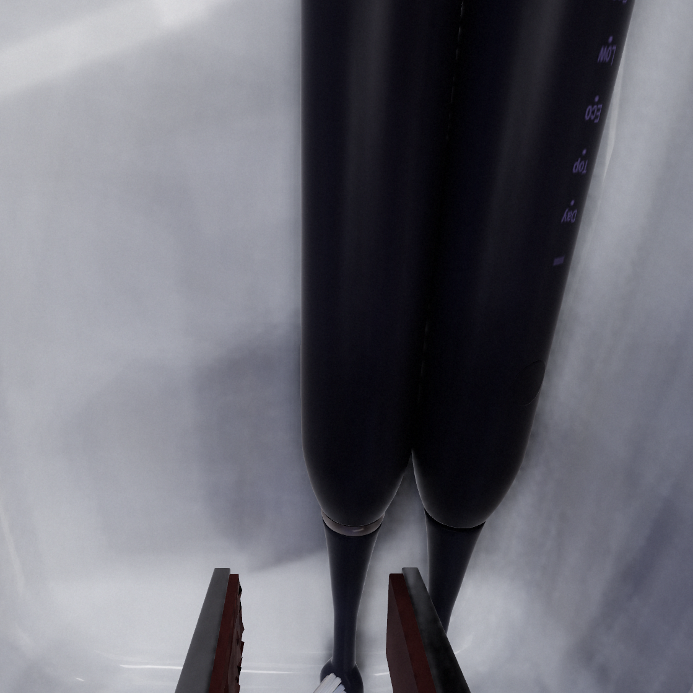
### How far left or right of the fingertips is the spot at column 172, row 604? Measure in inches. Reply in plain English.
Relative to the jaws, the side-to-side position of the spot at column 172, row 604 is 1.5 in to the left.

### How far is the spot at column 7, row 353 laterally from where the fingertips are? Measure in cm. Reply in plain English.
The lateral move that lines the hand up with the spot at column 7, row 353 is 6.8 cm to the left.

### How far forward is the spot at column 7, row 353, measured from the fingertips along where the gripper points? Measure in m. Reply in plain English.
The gripper's remaining advance to be level with the spot at column 7, row 353 is 0.012 m.

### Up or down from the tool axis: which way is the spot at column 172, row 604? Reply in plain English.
To aim directly at the spot at column 172, row 604, the end effector must shift, in its own frame, down.

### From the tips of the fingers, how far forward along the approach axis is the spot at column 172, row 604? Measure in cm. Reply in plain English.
For the fingertips to be even with the spot at column 172, row 604, the arm must advance 3.0 cm.

